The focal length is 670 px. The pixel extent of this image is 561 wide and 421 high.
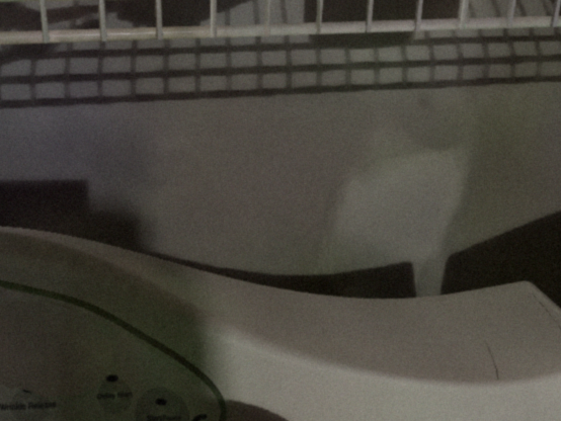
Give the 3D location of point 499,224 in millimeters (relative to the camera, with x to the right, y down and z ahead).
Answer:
(255, 15, 817)

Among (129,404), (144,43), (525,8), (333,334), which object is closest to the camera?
(129,404)

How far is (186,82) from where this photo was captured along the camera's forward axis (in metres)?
0.642

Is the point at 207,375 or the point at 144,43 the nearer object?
the point at 207,375

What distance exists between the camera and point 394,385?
0.418m

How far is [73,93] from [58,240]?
25.5cm

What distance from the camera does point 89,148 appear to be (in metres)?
0.638

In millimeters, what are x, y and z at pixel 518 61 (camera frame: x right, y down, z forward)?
(252, -160, 738)

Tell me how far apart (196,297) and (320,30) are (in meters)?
0.184

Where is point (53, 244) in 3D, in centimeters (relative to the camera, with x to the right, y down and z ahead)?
(-13.5, 2.0, 38.7)

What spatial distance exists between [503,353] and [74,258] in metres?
0.289

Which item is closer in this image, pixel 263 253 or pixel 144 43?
pixel 144 43

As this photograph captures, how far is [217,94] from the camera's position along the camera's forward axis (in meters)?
0.655

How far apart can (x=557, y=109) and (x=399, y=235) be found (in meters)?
0.222

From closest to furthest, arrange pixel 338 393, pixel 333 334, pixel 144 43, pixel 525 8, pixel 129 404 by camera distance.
1. pixel 129 404
2. pixel 338 393
3. pixel 333 334
4. pixel 144 43
5. pixel 525 8

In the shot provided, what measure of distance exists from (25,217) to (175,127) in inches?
6.90

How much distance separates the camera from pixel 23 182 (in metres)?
0.632

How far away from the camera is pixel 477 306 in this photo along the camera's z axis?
516 mm

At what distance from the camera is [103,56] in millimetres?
608

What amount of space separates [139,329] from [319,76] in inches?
14.91

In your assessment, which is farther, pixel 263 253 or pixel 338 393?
pixel 263 253

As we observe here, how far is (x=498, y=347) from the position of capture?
1.553 ft

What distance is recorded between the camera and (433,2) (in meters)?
0.684
